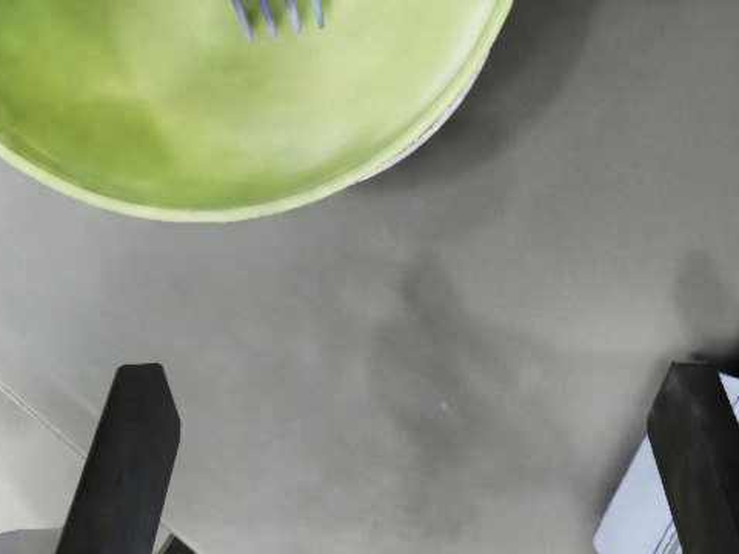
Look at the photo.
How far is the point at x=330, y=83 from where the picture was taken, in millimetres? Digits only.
225
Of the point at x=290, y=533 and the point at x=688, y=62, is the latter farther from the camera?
No.
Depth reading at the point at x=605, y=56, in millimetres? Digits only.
237
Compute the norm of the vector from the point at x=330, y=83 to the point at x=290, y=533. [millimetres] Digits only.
166
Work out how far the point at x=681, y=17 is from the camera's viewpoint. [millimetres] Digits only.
233
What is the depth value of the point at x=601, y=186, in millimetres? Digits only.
246
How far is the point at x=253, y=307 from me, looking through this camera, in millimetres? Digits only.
264
